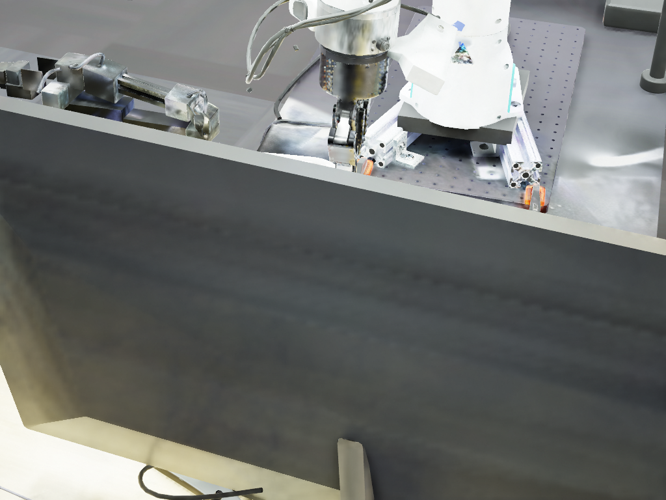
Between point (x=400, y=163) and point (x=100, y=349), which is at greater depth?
point (x=400, y=163)

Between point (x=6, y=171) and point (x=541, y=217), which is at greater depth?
point (x=6, y=171)

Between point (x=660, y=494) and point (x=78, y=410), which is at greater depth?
point (x=78, y=410)

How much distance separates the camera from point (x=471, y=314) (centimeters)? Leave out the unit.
86.1

